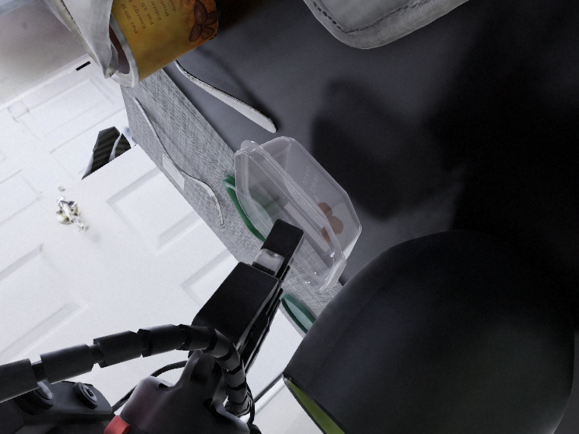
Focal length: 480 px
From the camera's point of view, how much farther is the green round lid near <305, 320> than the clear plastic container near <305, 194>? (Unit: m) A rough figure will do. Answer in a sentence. The extra depth of the green round lid near <305, 320> over the clear plastic container near <305, 194> is 0.38 meters.
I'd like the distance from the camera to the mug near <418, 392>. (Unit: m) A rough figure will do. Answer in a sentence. The mug near <418, 392> lies at roughly 0.17 meters from the camera.
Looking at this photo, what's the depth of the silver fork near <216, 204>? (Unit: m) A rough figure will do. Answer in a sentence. Looking through the camera, the silver fork near <216, 204> is about 0.58 meters away.
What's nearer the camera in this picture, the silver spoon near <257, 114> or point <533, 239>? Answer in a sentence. Comparing the silver spoon near <257, 114> with point <533, 239>, the nearer to the camera is point <533, 239>.
